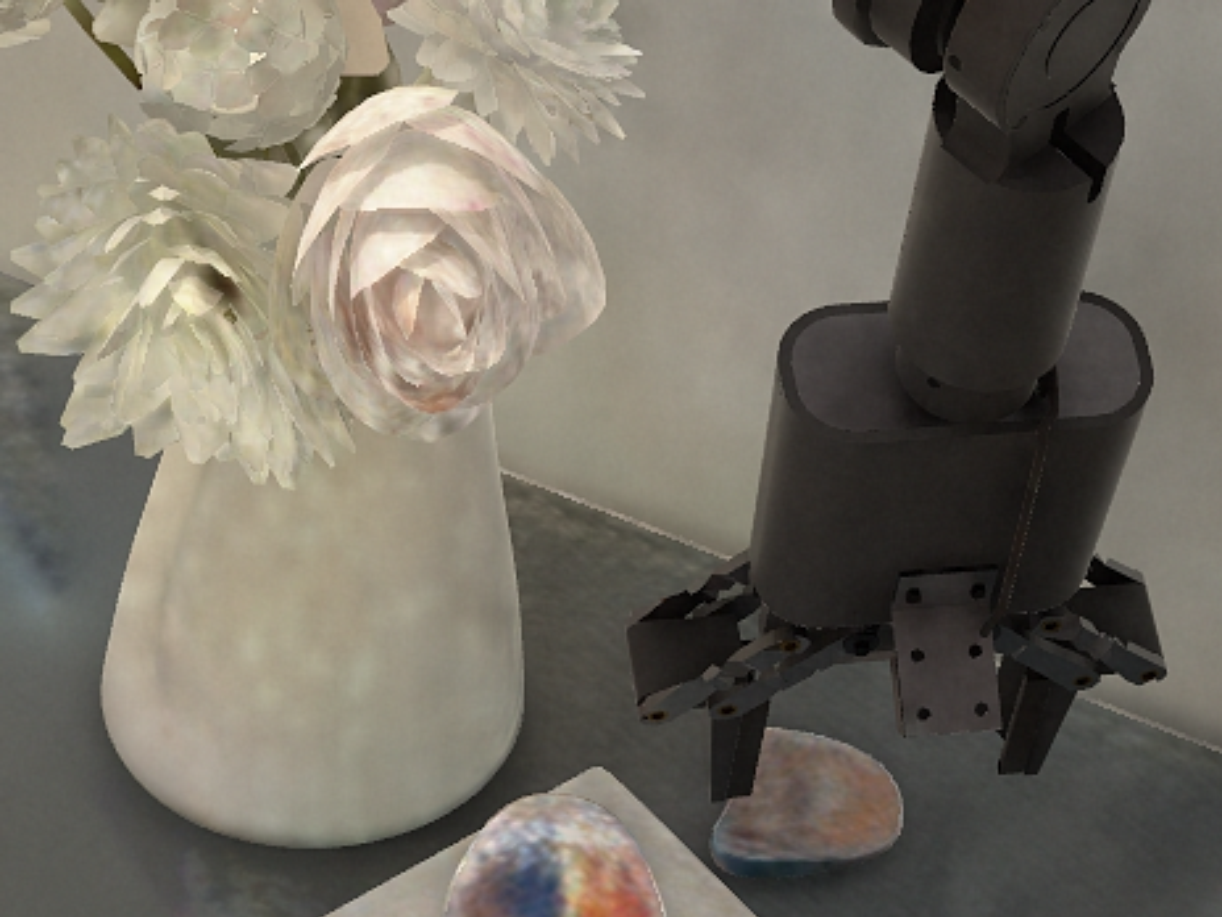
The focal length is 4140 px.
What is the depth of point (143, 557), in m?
1.195
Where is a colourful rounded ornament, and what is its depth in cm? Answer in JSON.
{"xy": [575, 876], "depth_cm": 111.5}
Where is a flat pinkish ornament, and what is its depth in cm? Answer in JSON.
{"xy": [807, 789], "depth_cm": 126.2}
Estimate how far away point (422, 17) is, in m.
1.035
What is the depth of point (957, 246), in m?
1.002
